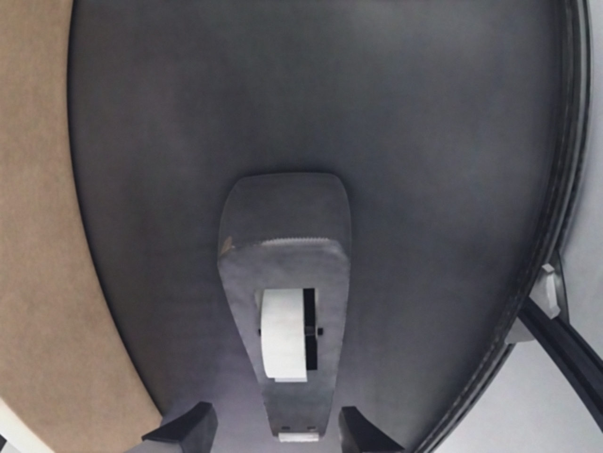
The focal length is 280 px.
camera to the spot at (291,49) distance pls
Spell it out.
one hundred twenty-eight millimetres
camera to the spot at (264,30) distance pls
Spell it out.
one hundred twenty-four millimetres
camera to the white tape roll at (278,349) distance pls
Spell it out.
one hundred nineteen millimetres
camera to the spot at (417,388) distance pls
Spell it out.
two hundred twenty-nine millimetres
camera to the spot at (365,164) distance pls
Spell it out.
one hundred fifty-two millimetres
